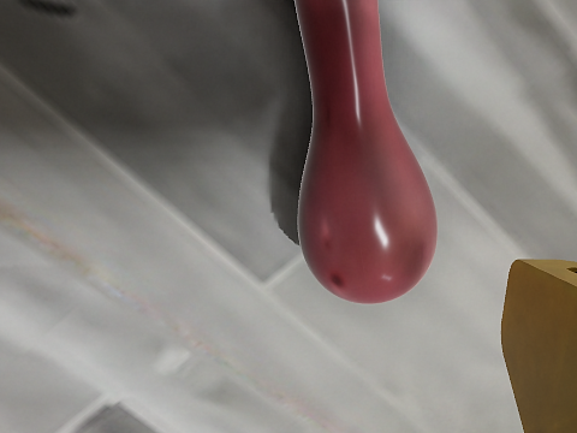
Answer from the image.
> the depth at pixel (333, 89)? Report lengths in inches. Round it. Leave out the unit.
7
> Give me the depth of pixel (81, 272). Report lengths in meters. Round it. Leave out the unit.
0.23
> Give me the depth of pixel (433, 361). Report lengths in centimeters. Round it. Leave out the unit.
24
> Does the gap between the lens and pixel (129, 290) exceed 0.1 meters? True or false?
True
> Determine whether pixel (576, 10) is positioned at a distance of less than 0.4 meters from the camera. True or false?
True
